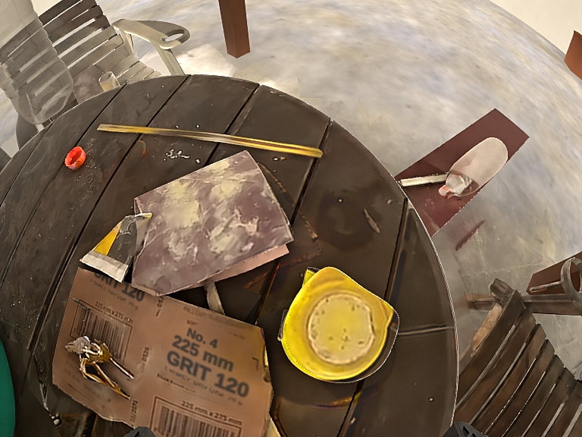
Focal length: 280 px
(1) Estimate the distance from the camera to the folded purple sandpaper located at [186, 218]. Give it in m.
Solution: 0.235 m
(2) is point [286, 150] behind point [250, 335] depth-wise
Solution: yes
(3) So how far away from us is the slatted armchair located at [122, 63] in this picture? Give it in m.
Solution: 0.840 m
(4) I want to know how far the wooden stick located at [213, 298] is from the camera. Give it in m.
Solution: 0.218 m
(5) Give an estimate of the distance between the wooden stick located at [213, 298] and point [289, 328]. Give it in m.
Solution: 0.074 m
(6) As seen in the photo, which lies farther from the camera: point [491, 435] or the yellow tape measure located at [328, 344]?
Solution: point [491, 435]
(7) Given point [452, 205] and point [97, 296], return the one closer to the camera.
Solution: point [97, 296]
